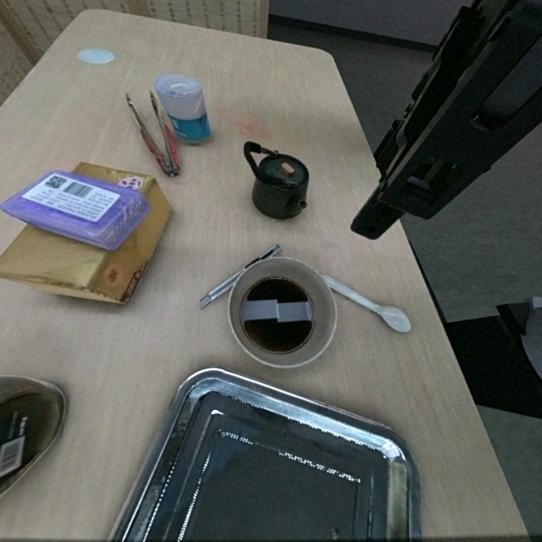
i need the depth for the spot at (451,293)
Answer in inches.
45.3 inches
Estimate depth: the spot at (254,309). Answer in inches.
9.1 inches
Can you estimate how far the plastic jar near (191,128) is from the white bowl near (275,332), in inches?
15.3 inches
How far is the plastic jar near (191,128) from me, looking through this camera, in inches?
13.4 inches
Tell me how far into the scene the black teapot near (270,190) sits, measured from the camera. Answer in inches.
10.8 inches
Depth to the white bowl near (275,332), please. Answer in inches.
8.8 inches
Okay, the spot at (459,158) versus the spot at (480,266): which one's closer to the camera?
the spot at (459,158)
